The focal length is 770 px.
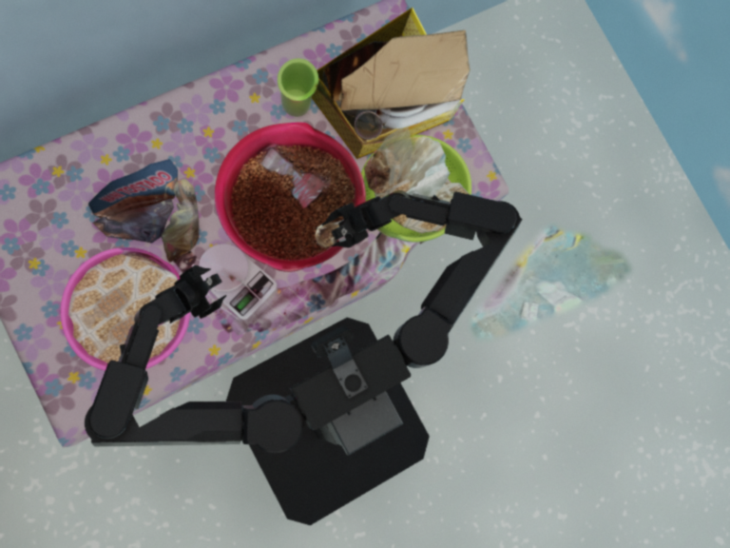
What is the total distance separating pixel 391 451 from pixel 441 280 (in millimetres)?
1186

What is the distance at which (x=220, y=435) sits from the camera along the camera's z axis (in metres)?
1.725

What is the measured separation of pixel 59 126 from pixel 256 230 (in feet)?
2.702

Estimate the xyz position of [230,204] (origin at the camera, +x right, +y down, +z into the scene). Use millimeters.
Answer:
(-396, -206, 2265)

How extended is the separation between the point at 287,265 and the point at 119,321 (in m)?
0.487

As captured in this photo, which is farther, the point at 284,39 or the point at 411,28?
the point at 284,39

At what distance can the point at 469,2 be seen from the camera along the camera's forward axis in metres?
3.339

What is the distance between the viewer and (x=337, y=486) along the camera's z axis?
282.9 centimetres

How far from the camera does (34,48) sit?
2059mm

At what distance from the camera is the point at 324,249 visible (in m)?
2.201

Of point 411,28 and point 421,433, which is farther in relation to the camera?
point 421,433

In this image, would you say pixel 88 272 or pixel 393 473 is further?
pixel 393 473

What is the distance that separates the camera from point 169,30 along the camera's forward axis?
232.2cm

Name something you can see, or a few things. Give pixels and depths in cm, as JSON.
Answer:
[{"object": "pink plastic container", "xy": [79, 349], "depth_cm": 209.3}, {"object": "large pink bowl", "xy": [289, 136], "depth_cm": 223.1}, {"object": "blue printed package", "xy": [118, 196], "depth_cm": 225.3}, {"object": "brown cardboard sheet", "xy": [388, 75], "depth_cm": 220.9}, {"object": "bright green plastic container", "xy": [304, 82], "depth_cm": 235.9}]

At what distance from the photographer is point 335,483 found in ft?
9.282

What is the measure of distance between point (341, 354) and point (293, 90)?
1022 millimetres

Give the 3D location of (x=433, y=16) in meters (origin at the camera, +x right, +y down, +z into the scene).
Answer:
(0.295, -1.101, 3.291)

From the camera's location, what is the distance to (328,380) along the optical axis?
176.8 centimetres
